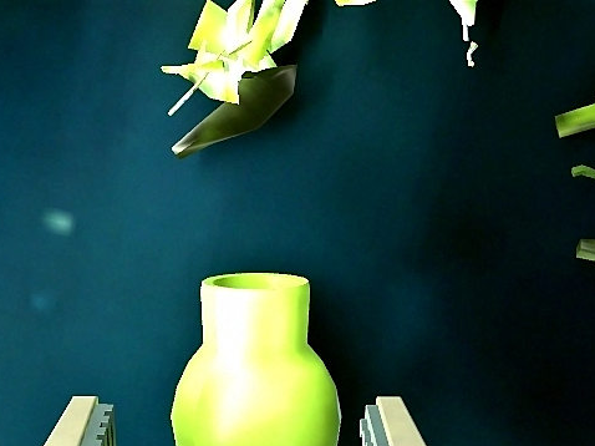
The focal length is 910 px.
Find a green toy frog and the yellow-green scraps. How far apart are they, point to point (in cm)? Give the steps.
Green toy frog: at (275, 429), depth ≈ 16.0 cm
Yellow-green scraps: at (229, 59), depth ≈ 16.2 cm
Gap in the image plane ≈ 6.6 cm
Depth gap = 16.2 - 16.0 = 0.2 cm
Distance = √(gap in the image plane² + depth gap²) = √(6.6² + 0.2²) = 6.6 cm
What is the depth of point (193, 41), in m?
0.16
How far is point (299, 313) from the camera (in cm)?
16.6
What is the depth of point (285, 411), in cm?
16.1
